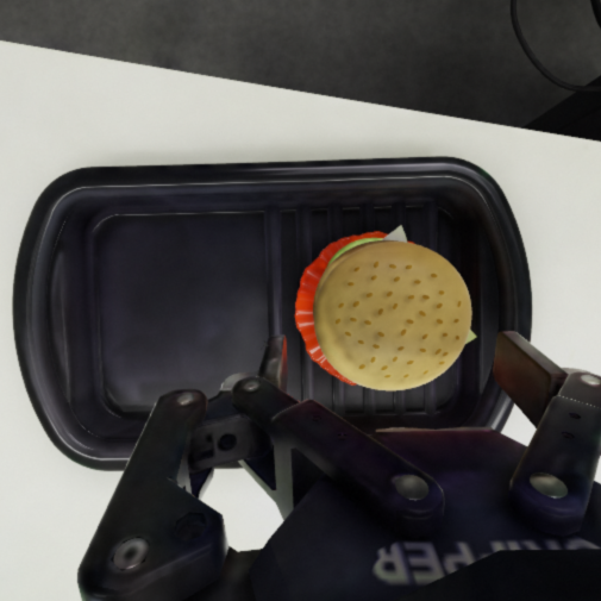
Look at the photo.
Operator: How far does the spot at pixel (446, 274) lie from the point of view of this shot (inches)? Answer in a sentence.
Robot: Looking through the camera, the spot at pixel (446, 274) is about 6.2 inches away.
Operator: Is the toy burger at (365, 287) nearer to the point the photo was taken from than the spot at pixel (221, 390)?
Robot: No
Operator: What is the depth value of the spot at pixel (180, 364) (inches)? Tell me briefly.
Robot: The depth of the spot at pixel (180, 364) is 8.9 inches.
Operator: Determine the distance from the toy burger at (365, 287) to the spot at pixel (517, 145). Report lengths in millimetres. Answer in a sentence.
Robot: The actual distance between the toy burger at (365, 287) and the spot at pixel (517, 145) is close to 135 millimetres.
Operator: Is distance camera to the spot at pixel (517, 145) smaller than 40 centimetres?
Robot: Yes
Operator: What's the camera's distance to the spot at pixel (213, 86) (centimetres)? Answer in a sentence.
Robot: In this image, the depth of the spot at pixel (213, 86) is roughly 21.4 centimetres.
